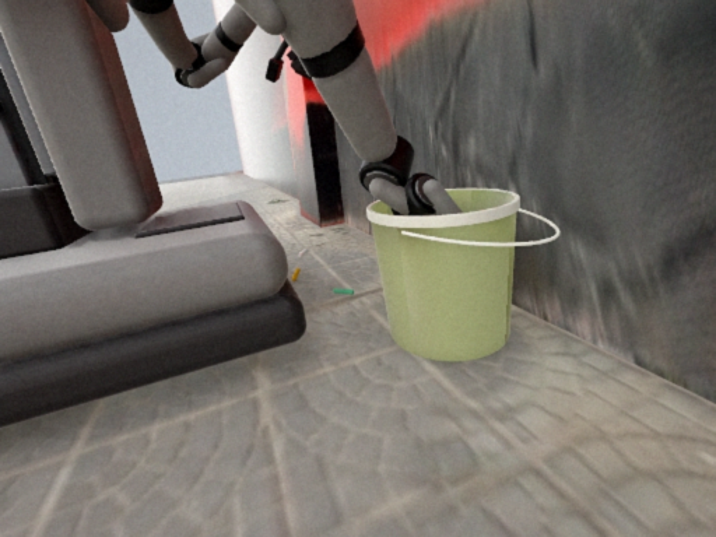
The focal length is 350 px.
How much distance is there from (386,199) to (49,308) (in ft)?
1.25

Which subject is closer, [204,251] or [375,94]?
[375,94]

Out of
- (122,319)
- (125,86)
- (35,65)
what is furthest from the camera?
(125,86)

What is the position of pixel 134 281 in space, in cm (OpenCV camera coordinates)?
(-24.1, 1.4, 37.3)

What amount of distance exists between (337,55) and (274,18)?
0.190 ft

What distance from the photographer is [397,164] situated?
1.381 ft

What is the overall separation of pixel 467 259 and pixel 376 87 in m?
0.21

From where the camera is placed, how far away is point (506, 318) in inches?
17.90

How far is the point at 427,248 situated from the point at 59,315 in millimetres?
393

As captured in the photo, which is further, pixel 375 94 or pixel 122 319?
pixel 122 319

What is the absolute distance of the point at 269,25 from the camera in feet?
0.92

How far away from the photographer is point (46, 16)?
0.40m

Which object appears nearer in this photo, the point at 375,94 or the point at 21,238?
the point at 375,94

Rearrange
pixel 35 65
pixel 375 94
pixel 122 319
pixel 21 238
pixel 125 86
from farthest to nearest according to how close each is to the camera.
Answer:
pixel 125 86 > pixel 21 238 > pixel 35 65 > pixel 122 319 > pixel 375 94

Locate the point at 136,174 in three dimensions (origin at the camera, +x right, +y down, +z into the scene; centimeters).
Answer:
(-30.8, -13.1, 48.1)

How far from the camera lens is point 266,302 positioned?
0.44m

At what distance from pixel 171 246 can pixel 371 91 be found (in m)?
0.28

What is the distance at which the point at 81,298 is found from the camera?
0.36 metres

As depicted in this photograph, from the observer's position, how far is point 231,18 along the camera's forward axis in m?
0.76

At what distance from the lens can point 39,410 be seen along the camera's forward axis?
366 mm

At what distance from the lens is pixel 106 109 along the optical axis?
0.44m

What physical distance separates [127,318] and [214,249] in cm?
11.7

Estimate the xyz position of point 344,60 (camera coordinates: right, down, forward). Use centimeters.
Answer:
(-1.2, -18.7, 31.2)
